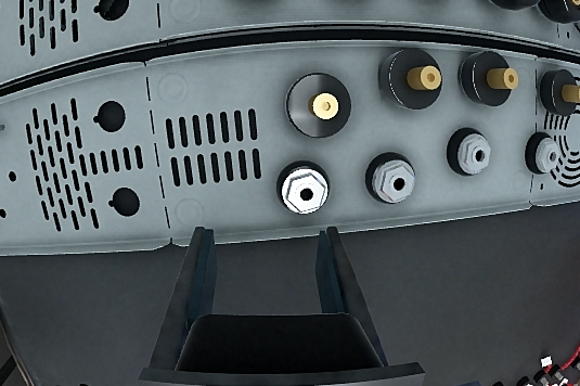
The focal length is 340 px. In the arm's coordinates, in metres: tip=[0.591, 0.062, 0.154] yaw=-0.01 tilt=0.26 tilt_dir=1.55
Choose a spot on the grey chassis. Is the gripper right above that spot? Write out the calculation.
Grey chassis: at (279, 144)
Spot straight below the gripper: (264, 204)
Gap right in the picture ≈ 0.009 m
Gap up in the picture ≈ 0.033 m
Picture right, in the arm's axes = (cos(yaw), sin(yaw)) = (cos(-0.01), sin(-0.01)) = (1.000, -0.010)
Picture up, in the arm's axes = (-sin(yaw), cos(yaw)) = (0.010, 1.000)
Move = gap right × picture right + gap up × picture up = 0.009 × (1.000, -0.010) + 0.033 × (0.010, 1.000) = (0.009, 0.033) m
New position = tip + move = (0.591, 0.062) + (0.009, 0.033) = (0.600, 0.095) m
Length of the move = √(0.009² + 0.033²) = 0.034 m
Lined up (within 0.02 m)? 0.034 ≥ 0.02, so no
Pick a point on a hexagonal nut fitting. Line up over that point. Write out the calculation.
Hexagonal nut fitting: at (308, 170)
Spot straight below the gripper: (264, 204)
Gap right in the picture ≈ 0.023 m
Gap up in the picture ≈ 0.021 m
Picture right, in the arm's axes = (cos(yaw), sin(yaw)) = (cos(-0.01), sin(-0.01)) = (1.000, -0.010)
Picture up, in the arm's axes = (-sin(yaw), cos(yaw)) = (0.010, 1.000)
Move = gap right × picture right + gap up × picture up = 0.023 × (1.000, -0.010) + 0.021 × (0.010, 1.000) = (0.023, 0.021) m
New position = tip + move = (0.591, 0.062) + (0.023, 0.021) = (0.614, 0.083) m
Length of the move = √(0.023² + 0.021²) = 0.031 m
Already lined up (within 0.02 m)? 0.031 ≥ 0.02, so no
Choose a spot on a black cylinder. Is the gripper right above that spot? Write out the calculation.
Black cylinder: at (323, 112)
Spot straight below the gripper: (264, 204)
Gap right in the picture ≈ 0.025 m
Gap up in the picture ≈ 0.052 m
Picture right, in the arm's axes = (cos(yaw), sin(yaw)) = (cos(-0.01), sin(-0.01)) = (1.000, -0.010)
Picture up, in the arm's axes = (-sin(yaw), cos(yaw)) = (0.010, 1.000)
Move = gap right × picture right + gap up × picture up = 0.025 × (1.000, -0.010) + 0.052 × (0.010, 1.000) = (0.026, 0.052) m
New position = tip + move = (0.591, 0.062) + (0.026, 0.052) = (0.617, 0.114) m
Length of the move = √(0.026² + 0.052²) = 0.058 m
Lined up (within 0.02 m)? 0.058 ≥ 0.02, so no
